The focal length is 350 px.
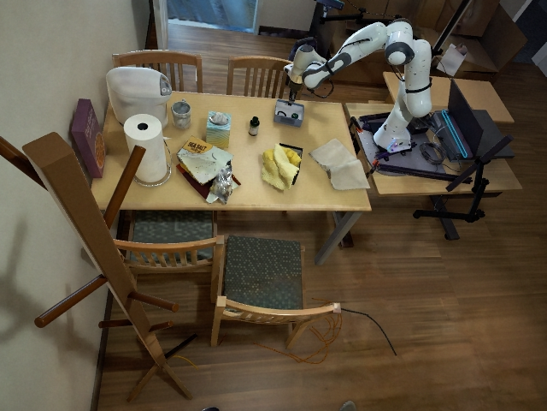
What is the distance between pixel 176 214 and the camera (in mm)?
1891

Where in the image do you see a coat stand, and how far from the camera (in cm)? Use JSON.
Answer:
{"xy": [62, 165], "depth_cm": 42.0}

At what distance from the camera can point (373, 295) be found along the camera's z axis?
2331 mm

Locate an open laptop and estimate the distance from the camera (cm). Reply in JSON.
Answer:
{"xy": [460, 116], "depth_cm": 196.9}

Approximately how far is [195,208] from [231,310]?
1.712 feet

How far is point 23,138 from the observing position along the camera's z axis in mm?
1010

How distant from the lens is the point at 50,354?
1.211m

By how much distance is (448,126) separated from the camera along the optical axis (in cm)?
208.8

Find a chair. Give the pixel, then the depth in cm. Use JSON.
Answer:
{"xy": [253, 290], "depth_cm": 174.1}

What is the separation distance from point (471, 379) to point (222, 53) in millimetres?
3322

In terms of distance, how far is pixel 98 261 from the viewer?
62.8cm

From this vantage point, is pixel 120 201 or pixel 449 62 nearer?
pixel 120 201

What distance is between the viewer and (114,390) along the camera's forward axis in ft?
5.894

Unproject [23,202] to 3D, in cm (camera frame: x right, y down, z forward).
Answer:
(-72.6, -0.9, 101.4)

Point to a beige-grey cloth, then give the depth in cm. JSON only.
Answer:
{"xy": [341, 159], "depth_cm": 186.7}

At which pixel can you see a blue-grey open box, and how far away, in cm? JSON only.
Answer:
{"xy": [287, 119], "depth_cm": 190.1}

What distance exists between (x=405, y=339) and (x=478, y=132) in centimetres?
131.0

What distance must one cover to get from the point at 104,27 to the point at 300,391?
87.60 inches

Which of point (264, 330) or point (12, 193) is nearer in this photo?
point (12, 193)

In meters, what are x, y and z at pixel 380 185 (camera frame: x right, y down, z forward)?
(0.578, -0.108, 1.880)

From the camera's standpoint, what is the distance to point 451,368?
2.165 meters

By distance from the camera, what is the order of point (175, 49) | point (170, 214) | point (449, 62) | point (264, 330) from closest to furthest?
1. point (170, 214)
2. point (264, 330)
3. point (449, 62)
4. point (175, 49)
